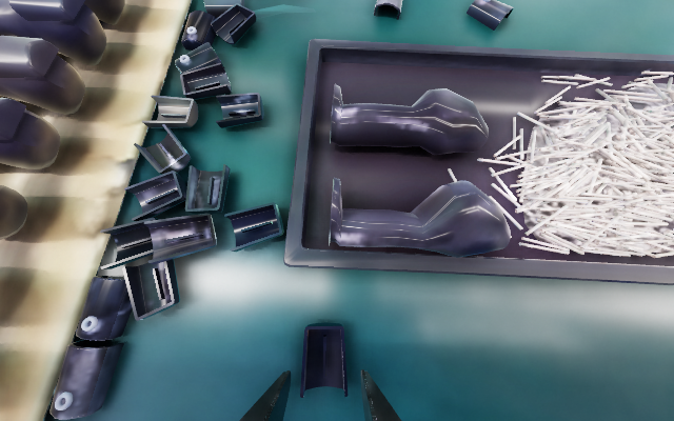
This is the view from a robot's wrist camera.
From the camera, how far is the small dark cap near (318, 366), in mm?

99 mm

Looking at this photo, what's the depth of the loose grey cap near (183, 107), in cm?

13.7 cm

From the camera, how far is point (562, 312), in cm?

10.9 cm

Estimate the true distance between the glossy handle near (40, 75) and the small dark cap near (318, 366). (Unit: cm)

19.9 cm

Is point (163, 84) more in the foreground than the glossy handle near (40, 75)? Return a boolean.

False

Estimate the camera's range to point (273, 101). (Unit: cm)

14.4 cm

